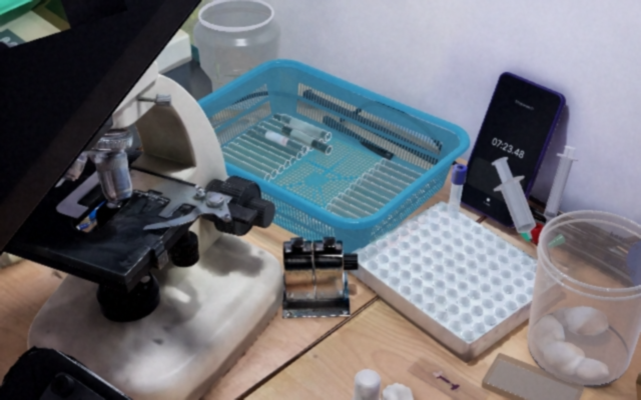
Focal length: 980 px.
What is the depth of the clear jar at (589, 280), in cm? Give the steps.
Real size ~ 15.9 cm
Edges: (578, 382), (597, 211)
Size in pixels = sqrt((597 - 578)**2 + (382 - 211)**2) = 172 px
Distance = focal length * real size / size in pixels = 980 * 15.9 / 172 = 90.6 cm
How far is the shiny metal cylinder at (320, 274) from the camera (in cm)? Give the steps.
Real size ~ 7.7 cm
Edges: (320, 240), (320, 317)
Size in pixels = 317 - 240 = 77 px
Distance = focal length * real size / size in pixels = 980 * 7.7 / 77 = 98.0 cm
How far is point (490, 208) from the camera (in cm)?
108.5
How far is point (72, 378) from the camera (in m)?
0.330
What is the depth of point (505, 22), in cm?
105.4
